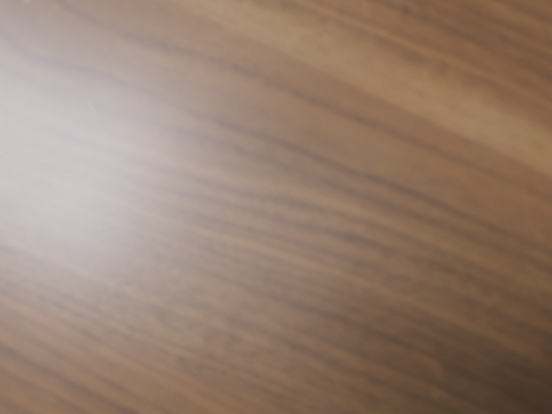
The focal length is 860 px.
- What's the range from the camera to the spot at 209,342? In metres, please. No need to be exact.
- 0.28 metres
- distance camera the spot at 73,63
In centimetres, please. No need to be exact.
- 27 centimetres
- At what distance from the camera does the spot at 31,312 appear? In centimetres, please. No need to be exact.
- 28 centimetres
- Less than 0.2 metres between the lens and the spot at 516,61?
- no
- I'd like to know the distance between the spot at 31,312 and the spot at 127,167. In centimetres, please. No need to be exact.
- 6 centimetres
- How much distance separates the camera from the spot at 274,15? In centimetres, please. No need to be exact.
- 27 centimetres
